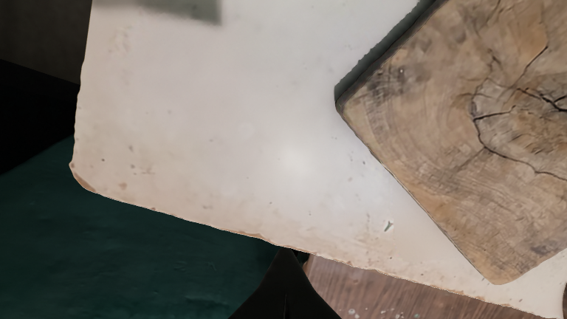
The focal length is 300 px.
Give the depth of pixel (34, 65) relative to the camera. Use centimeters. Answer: 86.3 cm
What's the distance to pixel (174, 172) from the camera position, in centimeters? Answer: 28.2 cm
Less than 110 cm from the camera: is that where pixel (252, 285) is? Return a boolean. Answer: True
